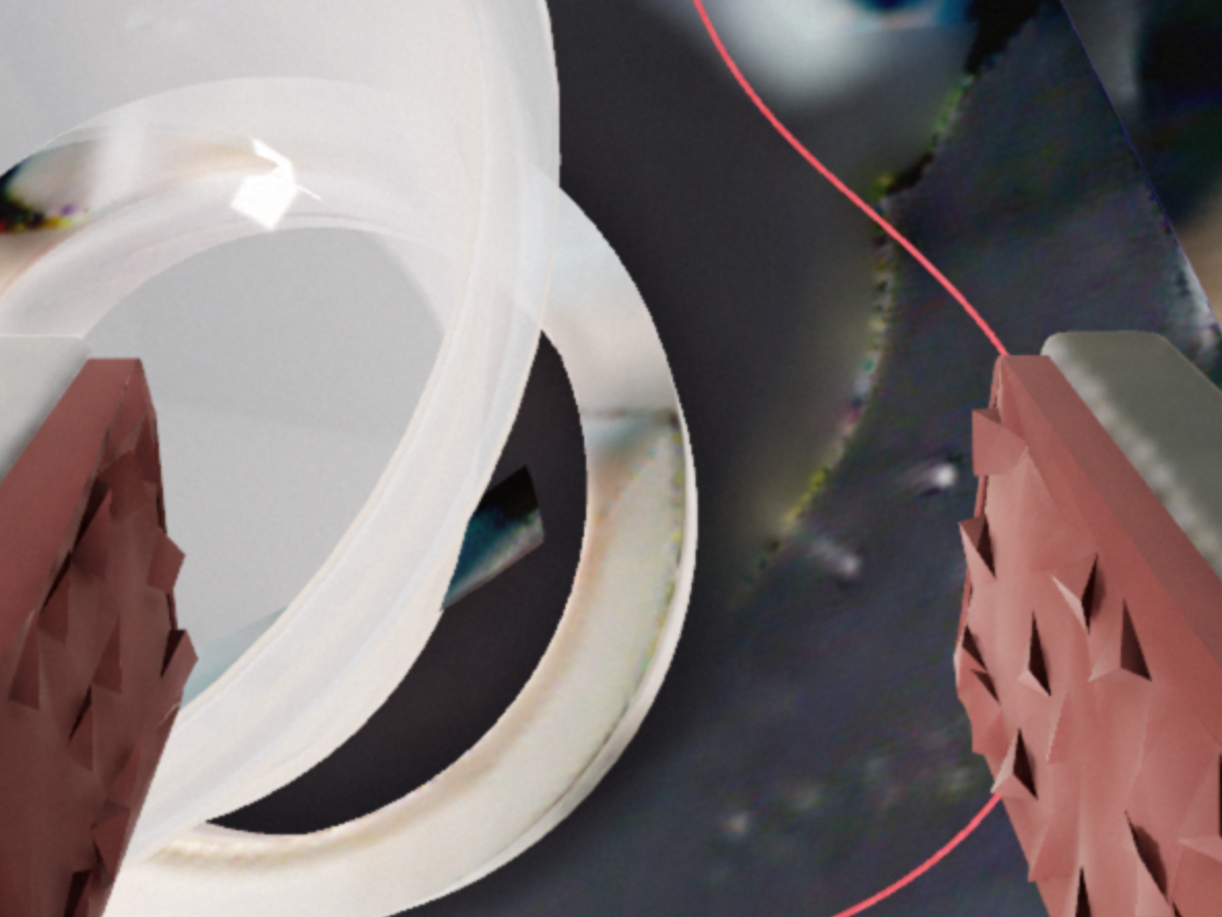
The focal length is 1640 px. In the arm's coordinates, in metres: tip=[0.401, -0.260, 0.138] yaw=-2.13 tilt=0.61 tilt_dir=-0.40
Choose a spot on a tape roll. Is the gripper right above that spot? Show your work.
Tape roll: pixel (614, 575)
Where the gripper would land: (685, 674)
Offset right in the picture ≈ -0.006 m
Offset up in the picture ≈ 0.010 m
Picture right, in the arm's axes = (cos(yaw), sin(yaw)) = (cos(-2.13), sin(-2.13)) = (-0.531, -0.848)
Picture up, in the arm's axes = (-sin(yaw), cos(yaw)) = (0.848, -0.531)
Move = offset right × picture right + offset up × picture up = -0.006 × (-0.531, -0.848) + 0.010 × (0.848, -0.531) = (0.012, 0.000) m
New position = tip + move = (0.401, -0.260) + (0.012, 0.000) = (0.413, -0.260) m
Distance to move = √(0.012² + 0.000²) = 0.012 m
Lined up (within 0.02 m)? 0.012 < 0.02, so yes
